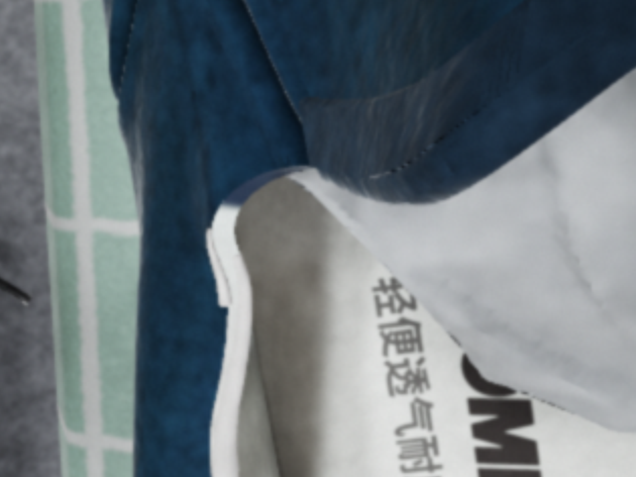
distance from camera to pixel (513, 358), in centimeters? 11.9
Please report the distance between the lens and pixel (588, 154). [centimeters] 9.4
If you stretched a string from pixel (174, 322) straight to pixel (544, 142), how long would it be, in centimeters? 3.6
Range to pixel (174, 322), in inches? 3.7
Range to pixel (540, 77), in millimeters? 52
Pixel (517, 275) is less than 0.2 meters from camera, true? Yes
